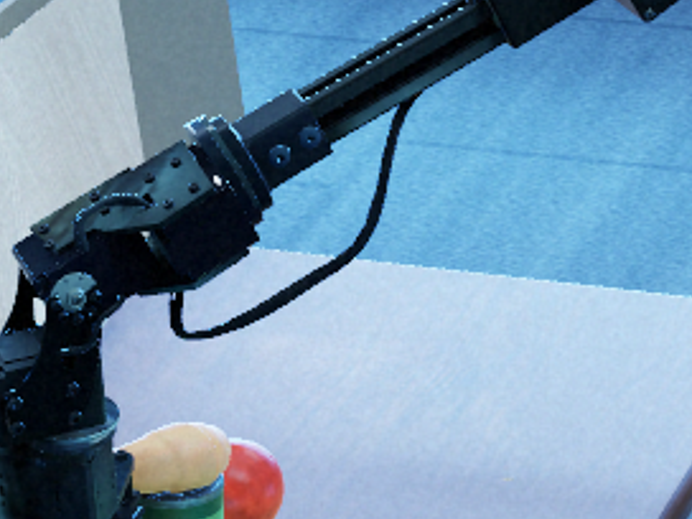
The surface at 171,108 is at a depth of 2.32 meters.
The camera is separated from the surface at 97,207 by 1.65 meters.
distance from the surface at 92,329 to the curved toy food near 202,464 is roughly 0.15 meters
